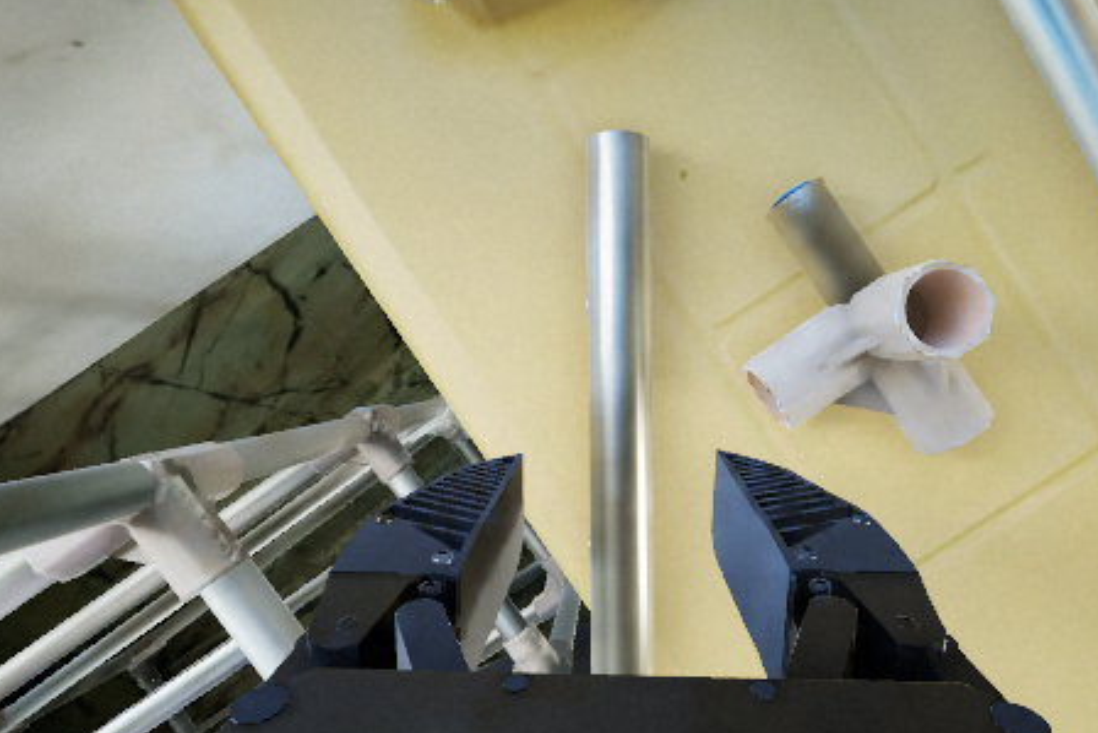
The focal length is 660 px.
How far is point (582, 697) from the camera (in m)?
0.064
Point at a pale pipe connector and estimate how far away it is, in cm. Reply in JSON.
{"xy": [890, 346], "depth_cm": 18.9}
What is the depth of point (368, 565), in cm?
11.4
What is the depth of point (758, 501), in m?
0.140
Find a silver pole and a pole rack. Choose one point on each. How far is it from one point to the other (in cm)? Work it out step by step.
Silver pole: at (611, 319), depth ≈ 21.4 cm
Pole rack: at (145, 523), depth ≈ 24.8 cm
Gap in the image plane ≈ 18.9 cm
Depth gap = 24.8 − 21.4 = 3.4 cm
Total distance = √(gap in the image plane² + depth gap²) = √(18.9² + 3.4²) = 19.2 cm
